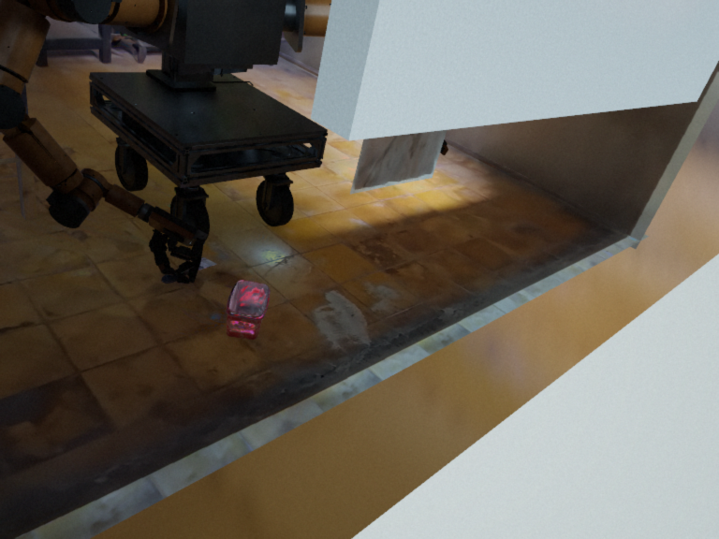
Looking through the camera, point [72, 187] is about 1.35 m away.
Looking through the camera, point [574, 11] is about 1.04 m away.
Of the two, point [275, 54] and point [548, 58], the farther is point [275, 54].
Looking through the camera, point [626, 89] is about 1.41 m away.
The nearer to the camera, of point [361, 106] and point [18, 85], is point [361, 106].
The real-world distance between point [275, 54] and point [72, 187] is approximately 0.80 m.
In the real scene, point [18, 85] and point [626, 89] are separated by 1.44 m, point to point.
